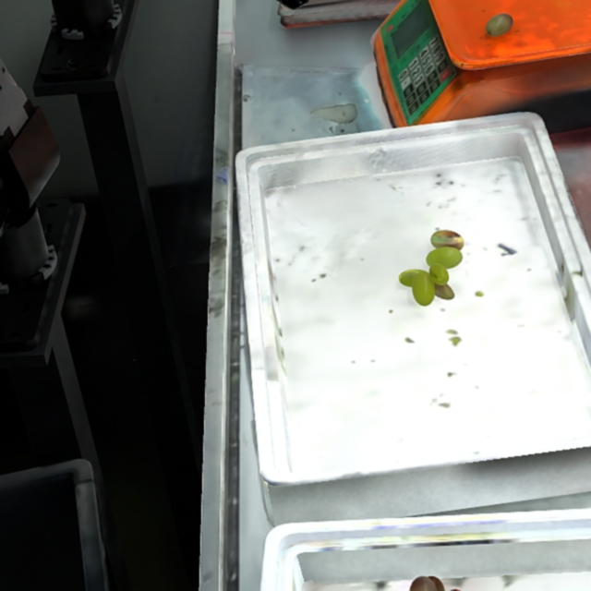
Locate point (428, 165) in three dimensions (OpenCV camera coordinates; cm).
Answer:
(12.9, -12.5, 163.7)

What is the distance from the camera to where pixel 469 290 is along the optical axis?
1488mm

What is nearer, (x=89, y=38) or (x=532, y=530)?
(x=532, y=530)

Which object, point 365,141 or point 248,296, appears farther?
point 365,141

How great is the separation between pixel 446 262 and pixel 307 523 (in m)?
0.35

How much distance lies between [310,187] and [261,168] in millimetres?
52

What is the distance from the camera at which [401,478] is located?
1.27 metres

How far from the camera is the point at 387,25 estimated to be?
5.948ft

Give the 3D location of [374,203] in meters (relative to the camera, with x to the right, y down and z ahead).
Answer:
(0.075, -0.087, 1.606)

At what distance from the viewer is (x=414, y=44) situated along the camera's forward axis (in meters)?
1.75

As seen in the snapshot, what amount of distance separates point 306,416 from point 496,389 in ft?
0.52

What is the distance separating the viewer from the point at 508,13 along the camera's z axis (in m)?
1.66

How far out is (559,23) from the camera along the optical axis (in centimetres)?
163.4

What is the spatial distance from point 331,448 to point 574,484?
19.5 cm

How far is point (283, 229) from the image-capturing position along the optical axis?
5.213ft

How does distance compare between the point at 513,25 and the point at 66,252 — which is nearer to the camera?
the point at 66,252

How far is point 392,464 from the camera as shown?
4.179 feet
